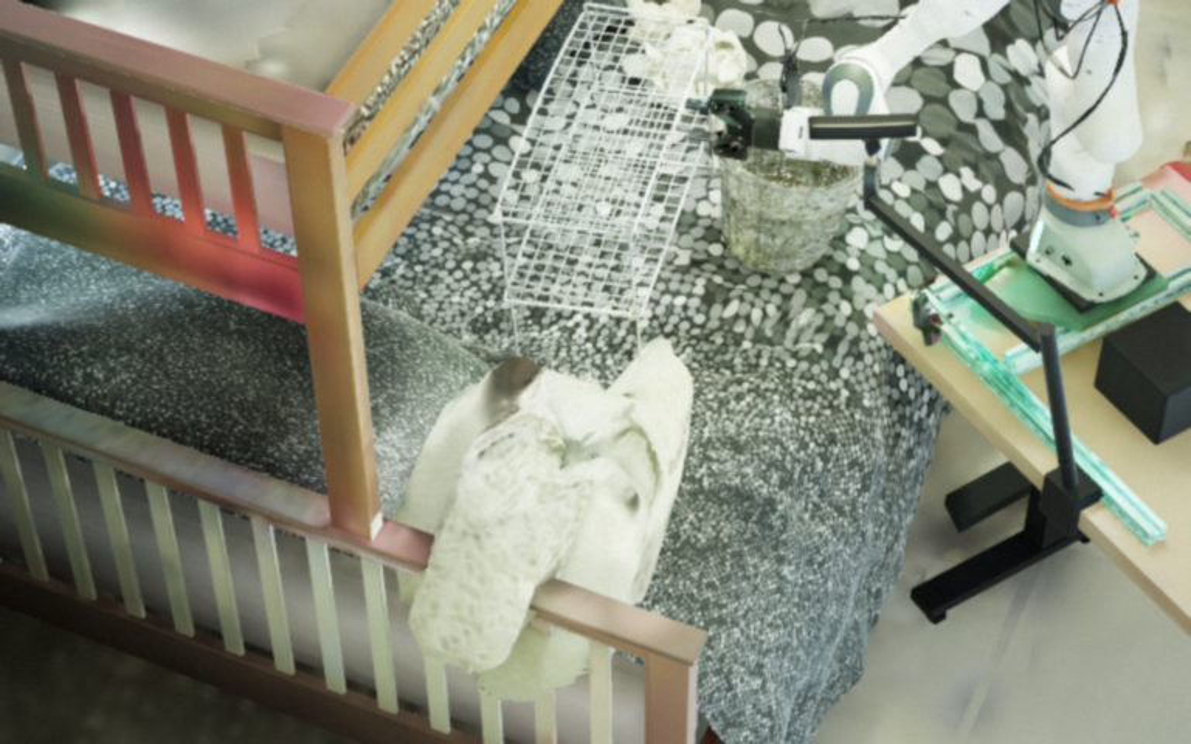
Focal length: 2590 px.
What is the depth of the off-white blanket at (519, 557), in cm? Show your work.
Real size ≈ 54.2 cm
Opposite edges: (480, 691), (572, 376)
Apparent size = √((572 − 480)² + (691 − 376)²) = 328 px
Depth = focal length × real size / apparent size = 2590 × 54.2 / 328 = 428.0 cm
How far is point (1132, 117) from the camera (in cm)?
434.1
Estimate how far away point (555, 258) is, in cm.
468.2
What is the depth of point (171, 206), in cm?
477.9
